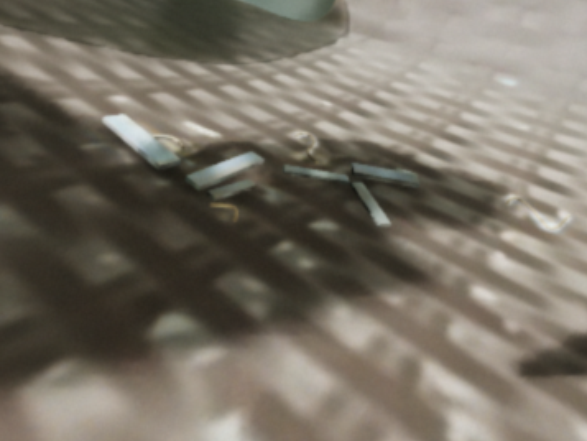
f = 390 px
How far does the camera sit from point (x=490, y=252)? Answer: roughly 111 millimeters
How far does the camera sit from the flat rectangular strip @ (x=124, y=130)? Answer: roughly 114 millimeters
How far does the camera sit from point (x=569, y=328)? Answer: roughly 90 millimeters
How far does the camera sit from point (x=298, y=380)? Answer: roughly 69 millimeters
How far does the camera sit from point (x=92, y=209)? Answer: roughly 91 millimeters
